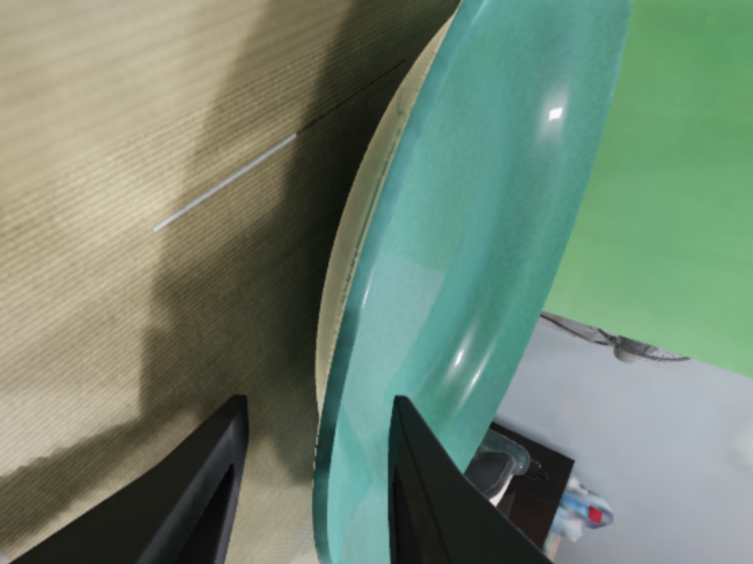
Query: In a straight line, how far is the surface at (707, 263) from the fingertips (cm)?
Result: 33.7cm
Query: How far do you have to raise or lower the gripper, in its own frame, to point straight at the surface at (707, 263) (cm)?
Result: 7.6cm down
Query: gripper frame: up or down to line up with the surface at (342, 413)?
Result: down
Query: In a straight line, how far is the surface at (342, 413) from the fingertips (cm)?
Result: 6.2cm
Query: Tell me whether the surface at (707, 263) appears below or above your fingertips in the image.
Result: above
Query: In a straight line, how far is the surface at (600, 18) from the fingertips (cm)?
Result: 19.6cm
